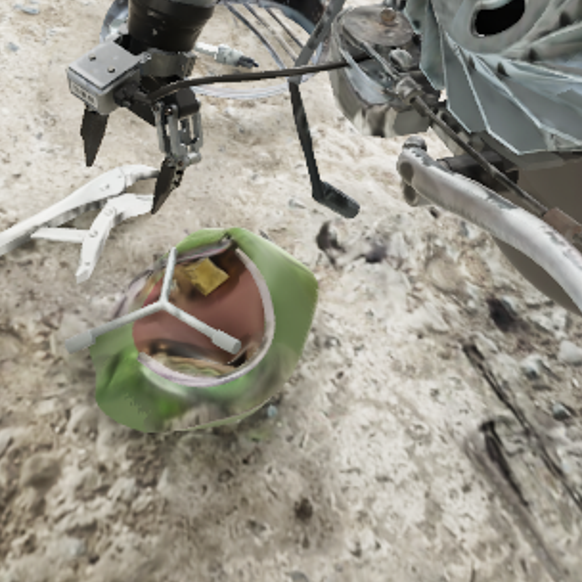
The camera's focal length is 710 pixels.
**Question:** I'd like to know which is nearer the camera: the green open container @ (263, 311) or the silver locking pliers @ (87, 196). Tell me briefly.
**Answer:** The green open container is nearer.

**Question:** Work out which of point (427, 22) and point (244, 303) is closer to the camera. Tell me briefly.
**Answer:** Point (427, 22), by the look of it.

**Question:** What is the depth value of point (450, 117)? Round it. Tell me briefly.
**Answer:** 17 in.

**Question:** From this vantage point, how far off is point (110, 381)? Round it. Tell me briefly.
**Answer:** Approximately 22 in.

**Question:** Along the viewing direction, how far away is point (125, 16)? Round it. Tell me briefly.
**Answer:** The camera is 32 in from point (125, 16).

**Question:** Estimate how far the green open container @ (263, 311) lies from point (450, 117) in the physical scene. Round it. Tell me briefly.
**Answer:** Close to 8 in.

